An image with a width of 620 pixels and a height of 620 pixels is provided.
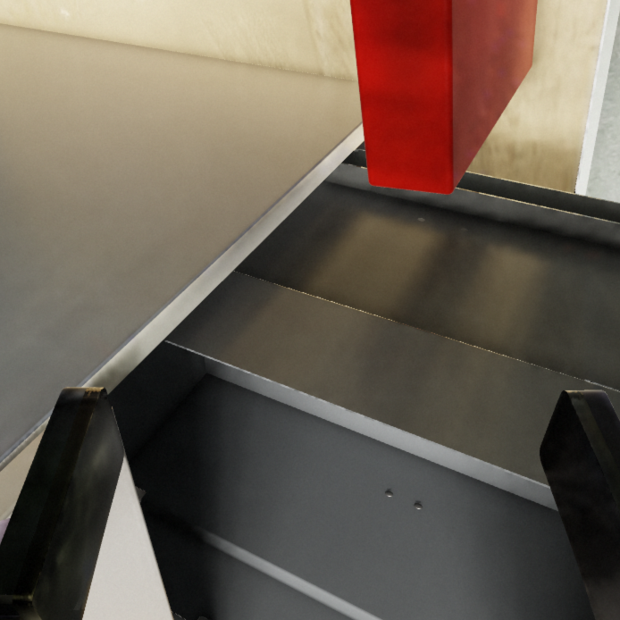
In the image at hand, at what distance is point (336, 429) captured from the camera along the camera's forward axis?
25.29 inches

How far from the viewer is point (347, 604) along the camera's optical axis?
51.2 cm

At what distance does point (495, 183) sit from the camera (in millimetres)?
400

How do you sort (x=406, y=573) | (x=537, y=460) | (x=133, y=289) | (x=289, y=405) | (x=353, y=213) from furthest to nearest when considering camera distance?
(x=289, y=405)
(x=406, y=573)
(x=353, y=213)
(x=133, y=289)
(x=537, y=460)

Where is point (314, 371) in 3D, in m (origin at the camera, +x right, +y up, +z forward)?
(0.002, -0.027, 0.278)

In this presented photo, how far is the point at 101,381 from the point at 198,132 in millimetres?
217

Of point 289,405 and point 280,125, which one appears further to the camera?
point 289,405

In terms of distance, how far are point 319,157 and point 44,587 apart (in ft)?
1.033

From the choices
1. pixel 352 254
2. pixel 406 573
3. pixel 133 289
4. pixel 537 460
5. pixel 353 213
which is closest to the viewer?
pixel 537 460

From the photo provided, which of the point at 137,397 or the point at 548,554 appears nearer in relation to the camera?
the point at 548,554

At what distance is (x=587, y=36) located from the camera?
388mm

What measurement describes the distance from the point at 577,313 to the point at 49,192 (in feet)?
0.964

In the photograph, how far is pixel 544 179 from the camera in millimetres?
458

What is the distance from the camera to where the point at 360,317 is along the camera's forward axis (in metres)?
0.305

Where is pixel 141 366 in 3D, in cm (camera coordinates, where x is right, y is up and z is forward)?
(-15.8, -5.2, 58.2)

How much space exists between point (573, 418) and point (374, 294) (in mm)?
226

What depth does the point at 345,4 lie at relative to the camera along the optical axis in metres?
0.445

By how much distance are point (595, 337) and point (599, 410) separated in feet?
0.716

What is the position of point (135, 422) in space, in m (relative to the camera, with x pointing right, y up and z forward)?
(-0.168, -0.107, 0.602)

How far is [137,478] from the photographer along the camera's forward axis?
0.599 m

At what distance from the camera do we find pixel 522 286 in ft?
1.114

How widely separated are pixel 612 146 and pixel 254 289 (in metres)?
1.189

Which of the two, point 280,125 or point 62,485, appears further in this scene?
point 280,125
